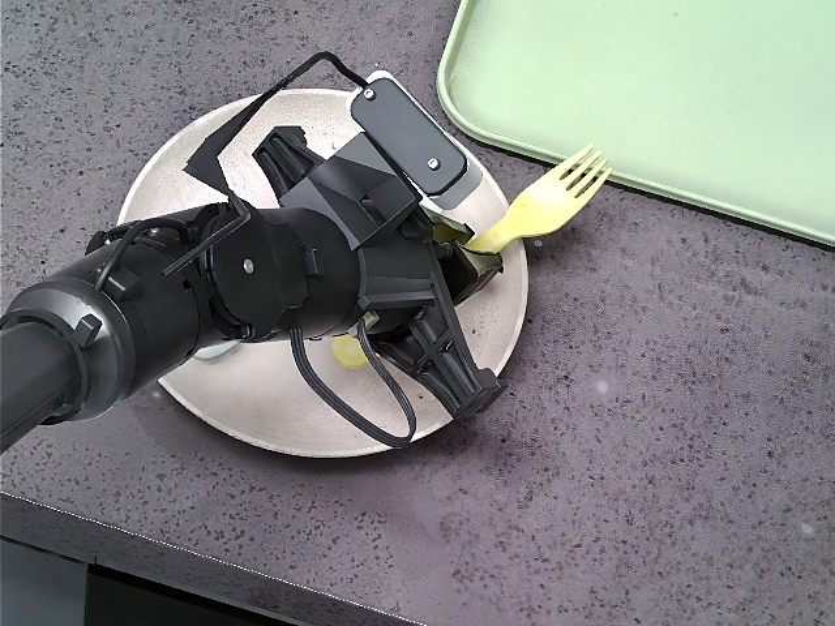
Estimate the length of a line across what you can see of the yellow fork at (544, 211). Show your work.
Actual span: about 2.5 cm
Opposite edges: (525, 189), (558, 228)
Apparent span = sqrt((558 - 525)^2 + (228 - 189)^2) = 51 px
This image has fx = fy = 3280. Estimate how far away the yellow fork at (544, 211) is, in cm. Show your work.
Distance = focal length * actual span / apparent span = 3280 * 2.5 / 51 = 160.8 cm
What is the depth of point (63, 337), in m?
1.248
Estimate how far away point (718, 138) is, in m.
1.636
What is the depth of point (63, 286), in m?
1.257
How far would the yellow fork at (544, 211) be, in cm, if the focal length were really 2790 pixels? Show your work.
Distance = focal length * actual span / apparent span = 2790 * 2.5 / 51 = 136.8 cm
